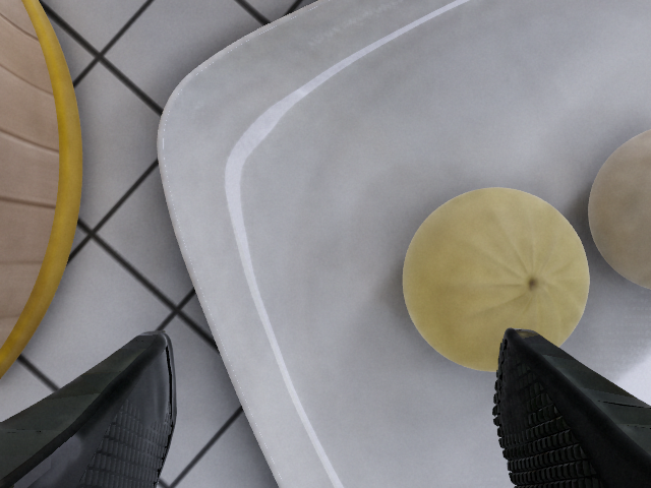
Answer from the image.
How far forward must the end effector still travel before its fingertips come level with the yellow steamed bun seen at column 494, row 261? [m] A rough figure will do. 0.03 meters
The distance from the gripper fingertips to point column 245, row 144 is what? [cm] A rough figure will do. 9 centimeters
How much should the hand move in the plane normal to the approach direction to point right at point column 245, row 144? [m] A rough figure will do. 0.03 meters to the left and 0.03 meters up
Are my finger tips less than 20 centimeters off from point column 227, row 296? yes
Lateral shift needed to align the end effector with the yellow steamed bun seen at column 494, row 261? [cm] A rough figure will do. 4 centimeters to the right
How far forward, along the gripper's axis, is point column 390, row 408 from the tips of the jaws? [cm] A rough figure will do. 5 centimeters
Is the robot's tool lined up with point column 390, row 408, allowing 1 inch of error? no
